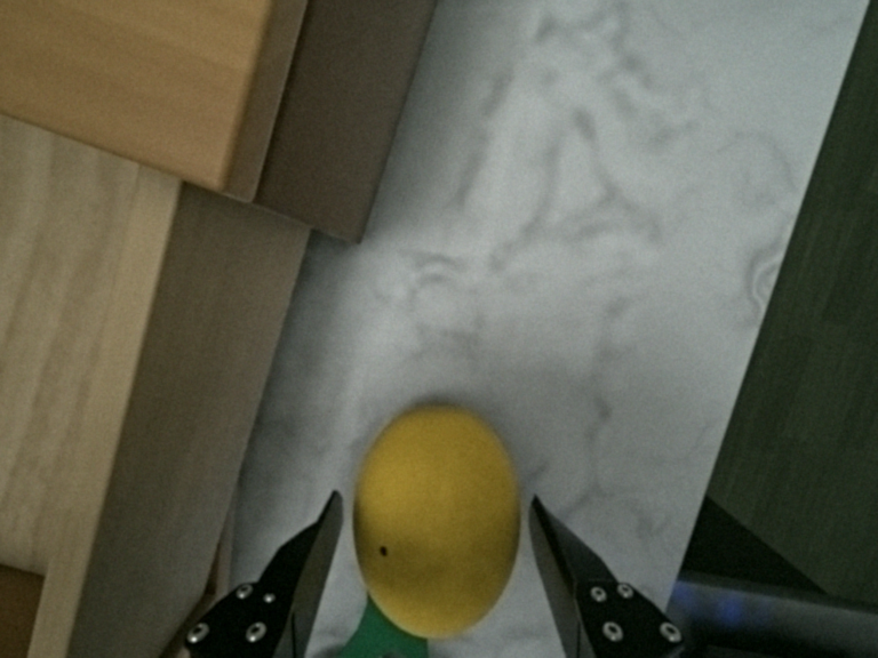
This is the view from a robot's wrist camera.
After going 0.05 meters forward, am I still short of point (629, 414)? Nope
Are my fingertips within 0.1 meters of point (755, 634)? Nope
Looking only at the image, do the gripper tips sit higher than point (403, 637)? Yep.
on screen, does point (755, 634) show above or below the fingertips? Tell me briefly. Point (755, 634) appears below the fingertips in the shot.
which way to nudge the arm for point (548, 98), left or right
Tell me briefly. right
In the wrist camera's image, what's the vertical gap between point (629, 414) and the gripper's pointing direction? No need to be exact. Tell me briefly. Offset is 0.04 meters up.
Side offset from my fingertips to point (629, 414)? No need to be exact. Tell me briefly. I'd say 0.11 meters right.
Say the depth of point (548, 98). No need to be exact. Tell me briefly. Its depth is about 0.18 meters.
